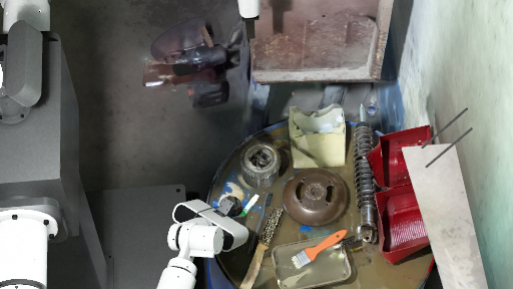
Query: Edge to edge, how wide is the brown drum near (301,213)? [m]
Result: I'd estimate 0.16 m.
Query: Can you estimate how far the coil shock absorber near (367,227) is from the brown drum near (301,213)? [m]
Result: My estimate is 0.16 m.
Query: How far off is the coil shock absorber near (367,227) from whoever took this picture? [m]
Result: 2.38 m, roughly.
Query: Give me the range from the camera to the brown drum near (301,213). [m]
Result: 2.41 m or so.
